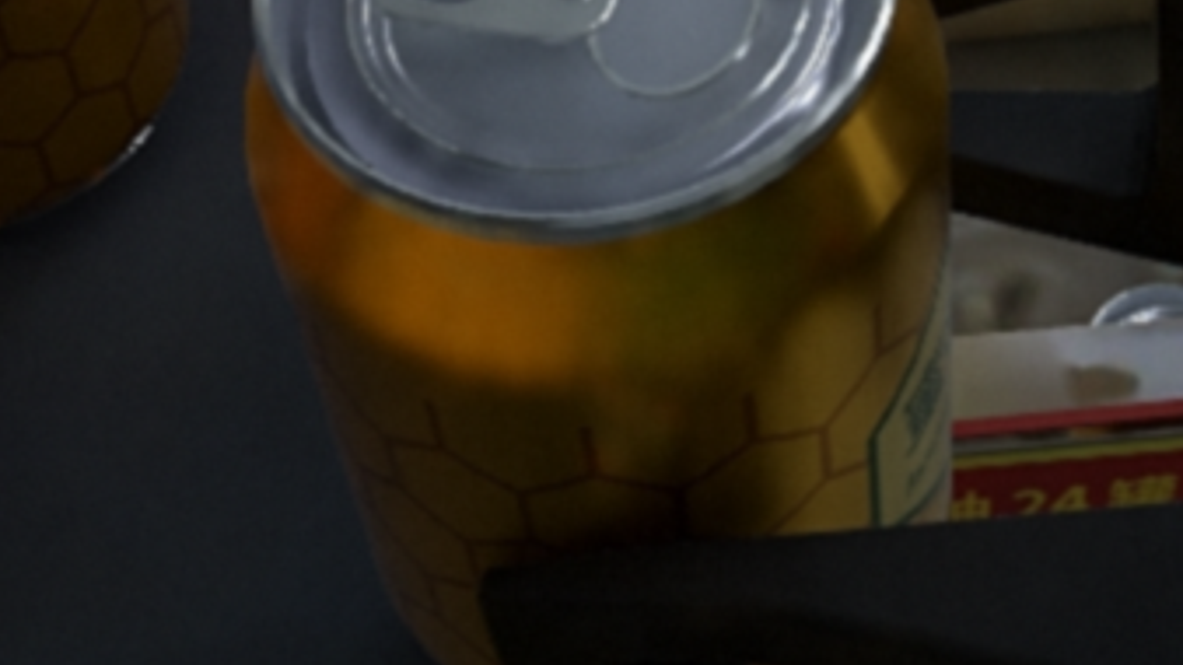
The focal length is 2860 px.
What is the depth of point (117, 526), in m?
0.357
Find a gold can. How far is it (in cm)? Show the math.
Position in the image: (659, 120)
Endpoints: (301, 341), (948, 126)
Apparent size = √((948 − 301)² + (341 − 126)²) = 682 px
Real size ≈ 6.2 cm
Distance = focal length × real size ÷ apparent size = 2860 × 6.2 ÷ 682 = 26.0 cm
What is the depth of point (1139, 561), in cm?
23.5
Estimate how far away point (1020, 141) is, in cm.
31.9
